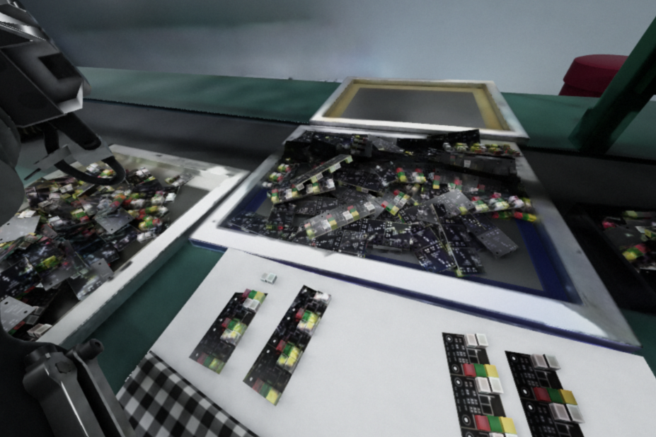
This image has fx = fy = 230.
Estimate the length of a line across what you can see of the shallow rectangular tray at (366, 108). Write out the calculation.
Real span ≈ 51.8 cm
Edge pixels: (330, 96), (514, 114)
Span in the image = √((514 - 330)² + (114 - 96)²) = 185 px
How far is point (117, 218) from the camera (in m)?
0.363
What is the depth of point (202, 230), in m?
0.351
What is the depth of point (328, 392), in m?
0.209
